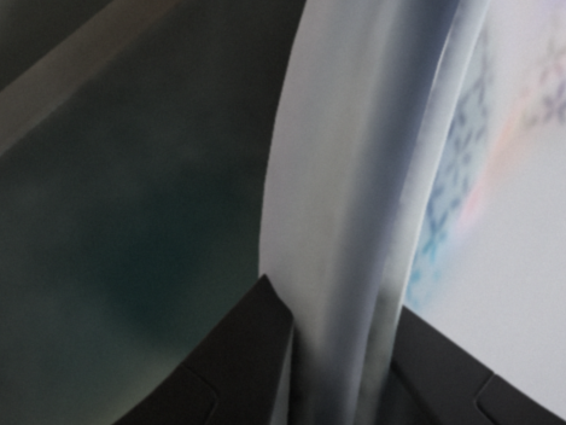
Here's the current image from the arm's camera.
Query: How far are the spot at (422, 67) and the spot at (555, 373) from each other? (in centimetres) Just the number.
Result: 21.0
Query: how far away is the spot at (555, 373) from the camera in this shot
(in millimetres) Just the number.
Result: 253
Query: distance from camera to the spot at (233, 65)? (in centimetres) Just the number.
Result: 31.6
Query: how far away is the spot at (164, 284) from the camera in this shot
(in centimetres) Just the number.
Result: 33.4
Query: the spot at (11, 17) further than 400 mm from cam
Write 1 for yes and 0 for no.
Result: 1
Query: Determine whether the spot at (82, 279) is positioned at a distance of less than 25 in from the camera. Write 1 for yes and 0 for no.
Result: 1
